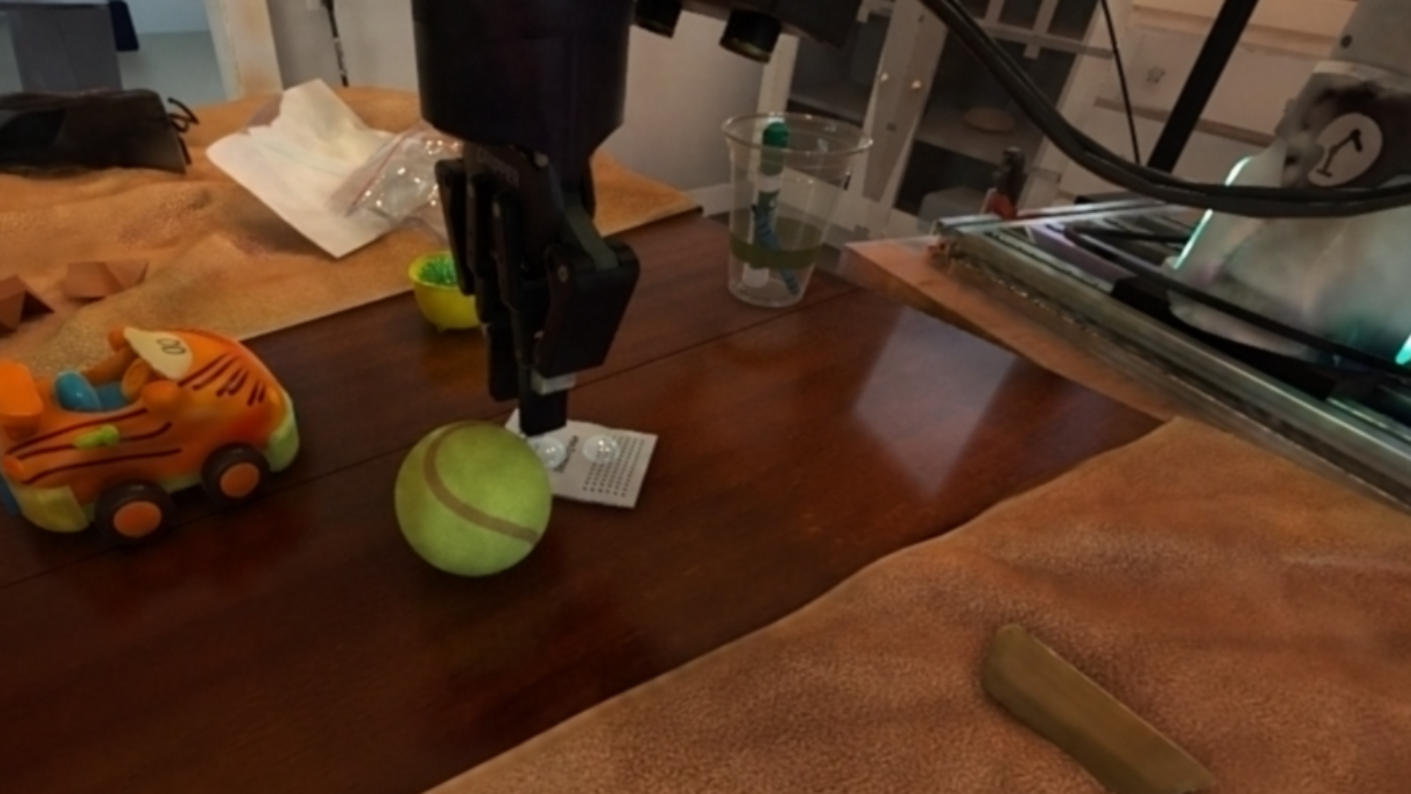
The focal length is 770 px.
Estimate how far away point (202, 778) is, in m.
0.251
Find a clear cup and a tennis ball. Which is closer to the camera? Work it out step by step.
Clear cup: at (788, 207), depth ~ 49.0 cm
Tennis ball: at (462, 473), depth ~ 28.8 cm
Depths: 28.8 < 49.0
Answer: tennis ball
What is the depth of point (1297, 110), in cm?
45.9
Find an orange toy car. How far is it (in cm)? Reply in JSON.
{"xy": [125, 428], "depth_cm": 32.4}
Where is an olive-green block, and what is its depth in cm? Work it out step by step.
Location: (1090, 723)
Opposite edges: (1069, 754), (1113, 697)
Apparent span = sqrt((1113 - 1069)**2 + (754 - 697)**2) = 72 px
Physical span ~ 2.5 cm
Depth = focal length * physical span / apparent span = 770 * 2.5 / 72 = 26.7 cm
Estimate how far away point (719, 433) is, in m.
0.421
